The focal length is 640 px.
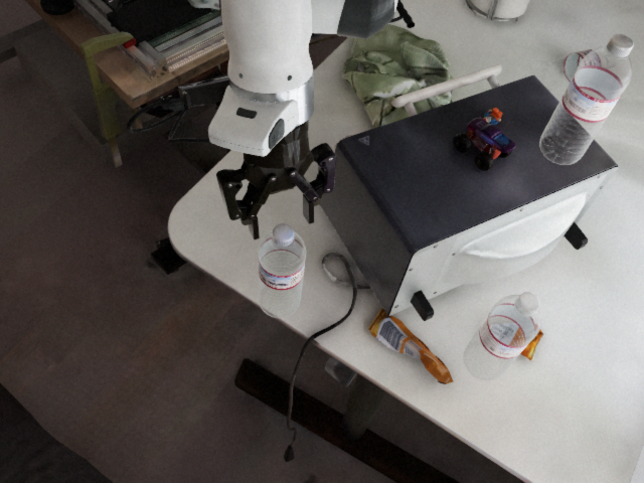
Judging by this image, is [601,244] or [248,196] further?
[601,244]

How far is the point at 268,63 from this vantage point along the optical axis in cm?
61.1

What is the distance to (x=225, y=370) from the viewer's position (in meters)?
1.690

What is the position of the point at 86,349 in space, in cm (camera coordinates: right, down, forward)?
(-61.9, 28.4, 169.3)

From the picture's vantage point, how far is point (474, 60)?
1.315 meters

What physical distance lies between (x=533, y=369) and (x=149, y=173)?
1.432 metres

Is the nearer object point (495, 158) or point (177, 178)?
point (495, 158)

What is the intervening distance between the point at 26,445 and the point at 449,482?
0.952 meters

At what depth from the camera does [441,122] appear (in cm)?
92.7

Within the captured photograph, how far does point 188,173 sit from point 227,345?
60.6 centimetres

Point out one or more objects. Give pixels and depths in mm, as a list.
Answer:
- microwave [425, 209]: 838 mm
- water bottle [485, 351]: 865 mm
- toy car [492, 149]: 864 mm
- orange snack bag [393, 334]: 943 mm
- power cord [290, 454]: 1413 mm

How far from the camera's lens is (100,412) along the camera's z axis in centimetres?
160.8

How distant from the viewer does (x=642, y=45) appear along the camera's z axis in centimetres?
138.9

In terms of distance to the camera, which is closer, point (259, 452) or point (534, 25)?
point (534, 25)

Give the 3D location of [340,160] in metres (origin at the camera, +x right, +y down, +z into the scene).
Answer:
(0.026, -0.115, 0.908)

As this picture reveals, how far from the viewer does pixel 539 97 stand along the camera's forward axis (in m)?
0.974

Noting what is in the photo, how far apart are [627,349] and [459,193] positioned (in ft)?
1.272

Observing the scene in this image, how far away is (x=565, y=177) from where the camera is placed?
0.889 metres
